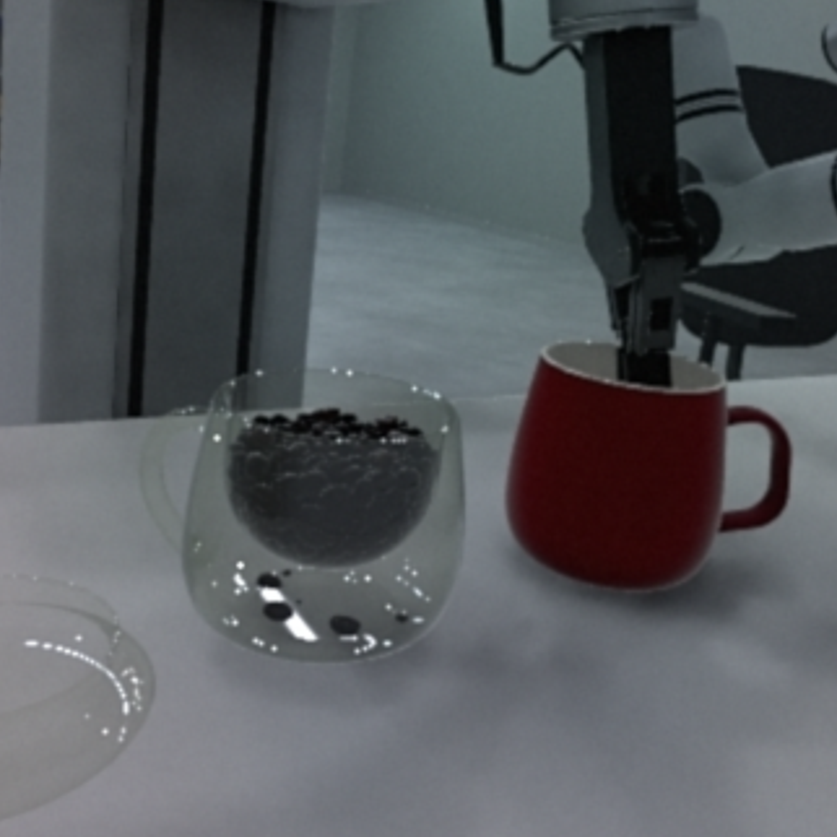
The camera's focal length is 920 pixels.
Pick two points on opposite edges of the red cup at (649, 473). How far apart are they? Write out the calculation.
Physical size ≈ 12.7 cm
Endpoints: (512, 447), (787, 500)
Size in pixels = sqrt((787 - 512)^2 + (500 - 447)^2) = 280 px
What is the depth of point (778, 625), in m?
0.361
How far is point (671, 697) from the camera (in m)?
0.303
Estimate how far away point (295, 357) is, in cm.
75.5
